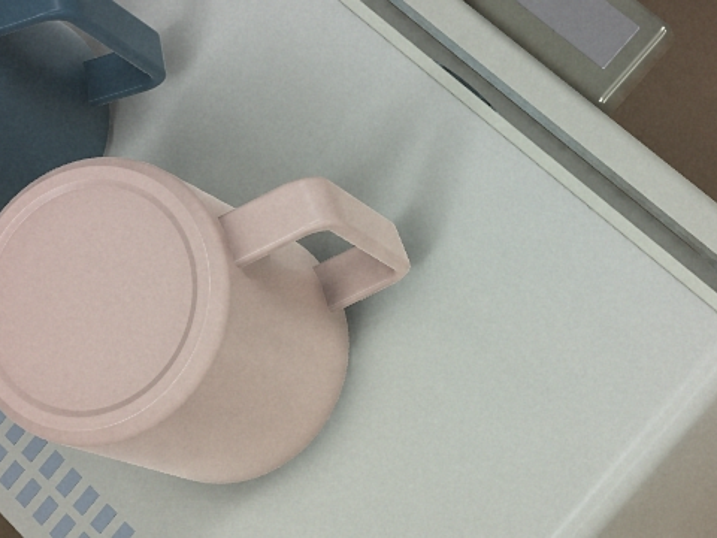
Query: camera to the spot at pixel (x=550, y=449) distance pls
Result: Approx. 60.6 cm
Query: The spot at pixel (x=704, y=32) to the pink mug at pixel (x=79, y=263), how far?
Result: Approx. 34.9 cm
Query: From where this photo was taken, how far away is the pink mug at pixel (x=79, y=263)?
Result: Approx. 56.2 cm
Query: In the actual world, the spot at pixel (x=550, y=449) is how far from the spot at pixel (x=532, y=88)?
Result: Approx. 10.8 cm
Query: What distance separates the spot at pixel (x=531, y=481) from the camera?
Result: Approx. 60.6 cm
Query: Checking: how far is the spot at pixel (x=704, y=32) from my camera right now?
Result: Approx. 82.6 cm
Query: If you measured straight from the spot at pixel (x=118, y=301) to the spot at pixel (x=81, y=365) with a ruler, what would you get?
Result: Approx. 2.0 cm
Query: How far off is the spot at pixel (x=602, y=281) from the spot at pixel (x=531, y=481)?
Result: Approx. 6.2 cm
